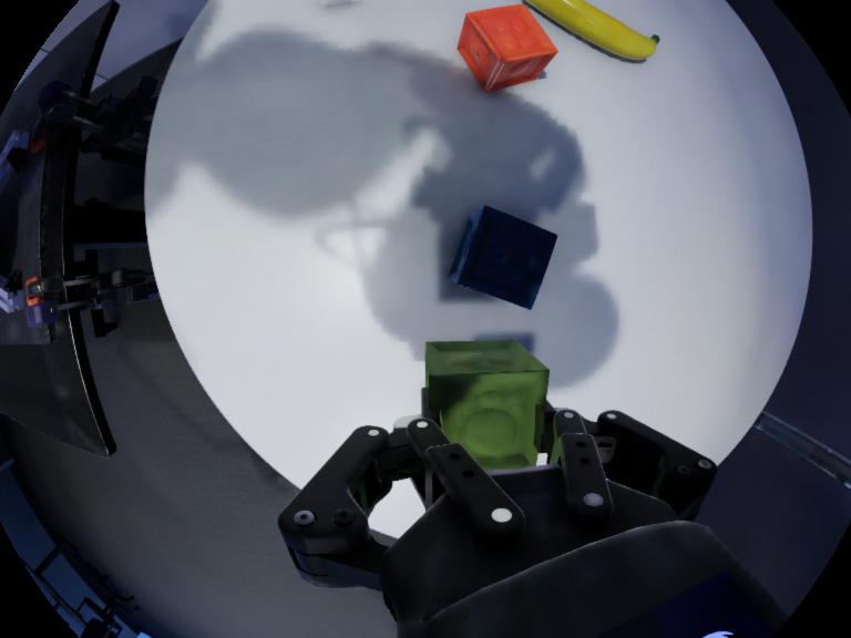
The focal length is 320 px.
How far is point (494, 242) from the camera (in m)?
0.202
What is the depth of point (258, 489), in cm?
114.0
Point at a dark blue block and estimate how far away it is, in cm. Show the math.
Position in the image: (488, 257)
Endpoints: (489, 294), (517, 217)
Apparent size = √((517 - 489)² + (294 - 217)²) = 82 px
Real size ≈ 5.4 cm
Depth = focal length × real size / apparent size = 320 × 5.4 / 82 = 21.1 cm
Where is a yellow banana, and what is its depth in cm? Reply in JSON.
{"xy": [616, 42], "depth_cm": 19.0}
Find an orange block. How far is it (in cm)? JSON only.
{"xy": [512, 45], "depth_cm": 17.2}
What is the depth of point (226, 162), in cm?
22.6
